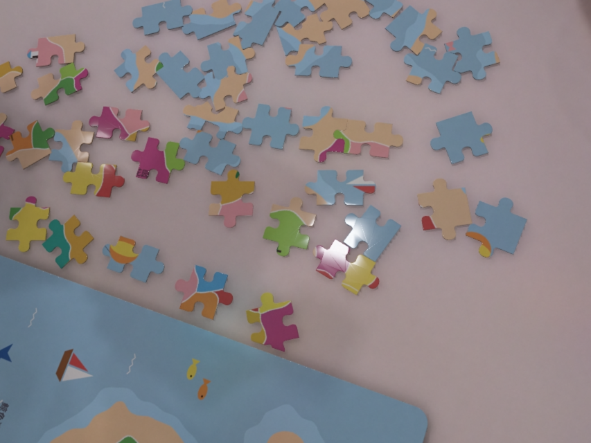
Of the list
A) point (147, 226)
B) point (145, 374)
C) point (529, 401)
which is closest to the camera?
point (529, 401)

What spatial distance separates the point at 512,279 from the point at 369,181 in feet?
0.318

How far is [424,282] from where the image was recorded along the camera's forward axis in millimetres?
293

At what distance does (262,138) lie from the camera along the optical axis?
1.067ft

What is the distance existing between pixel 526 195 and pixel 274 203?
0.146 meters

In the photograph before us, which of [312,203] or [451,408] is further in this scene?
[312,203]

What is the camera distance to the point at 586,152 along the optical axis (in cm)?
29.8

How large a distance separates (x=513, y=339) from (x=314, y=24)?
225 millimetres

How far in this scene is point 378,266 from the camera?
29.9 centimetres

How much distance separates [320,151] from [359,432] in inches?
6.35

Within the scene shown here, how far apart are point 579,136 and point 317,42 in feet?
0.547

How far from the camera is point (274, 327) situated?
0.974 feet

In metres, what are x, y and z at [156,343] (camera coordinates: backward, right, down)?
(-0.301, -0.081, 0.071)

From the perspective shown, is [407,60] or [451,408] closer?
[451,408]

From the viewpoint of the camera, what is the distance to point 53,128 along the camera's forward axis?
1.136 ft

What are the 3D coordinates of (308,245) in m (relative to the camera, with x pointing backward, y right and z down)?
(-0.307, 0.008, 0.014)

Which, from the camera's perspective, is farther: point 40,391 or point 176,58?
point 176,58

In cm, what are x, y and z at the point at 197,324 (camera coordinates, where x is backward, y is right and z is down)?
(-30.4, -5.8, 6.1)

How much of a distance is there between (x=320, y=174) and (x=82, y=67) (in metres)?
0.183

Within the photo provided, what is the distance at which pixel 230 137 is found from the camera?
1.077ft

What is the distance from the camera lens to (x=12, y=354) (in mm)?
311

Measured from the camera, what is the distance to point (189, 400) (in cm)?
29.1

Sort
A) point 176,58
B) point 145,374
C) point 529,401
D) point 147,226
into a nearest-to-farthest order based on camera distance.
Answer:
point 529,401, point 145,374, point 147,226, point 176,58
